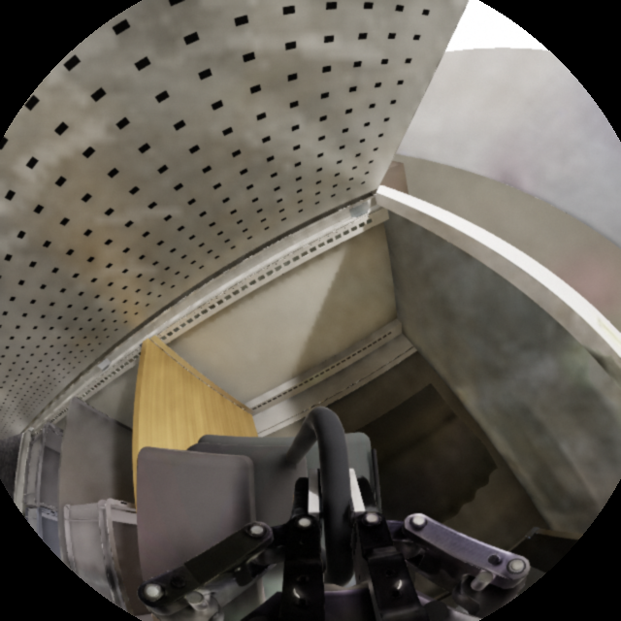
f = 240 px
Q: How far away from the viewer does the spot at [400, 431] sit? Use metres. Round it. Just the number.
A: 0.61
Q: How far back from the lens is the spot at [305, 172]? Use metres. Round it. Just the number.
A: 0.33
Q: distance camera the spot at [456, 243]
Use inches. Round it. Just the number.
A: 16
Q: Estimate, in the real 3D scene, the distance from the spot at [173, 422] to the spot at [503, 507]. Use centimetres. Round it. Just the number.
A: 103
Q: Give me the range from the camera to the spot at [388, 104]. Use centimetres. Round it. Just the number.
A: 24
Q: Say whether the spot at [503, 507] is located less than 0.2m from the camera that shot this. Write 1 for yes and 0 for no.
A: 0
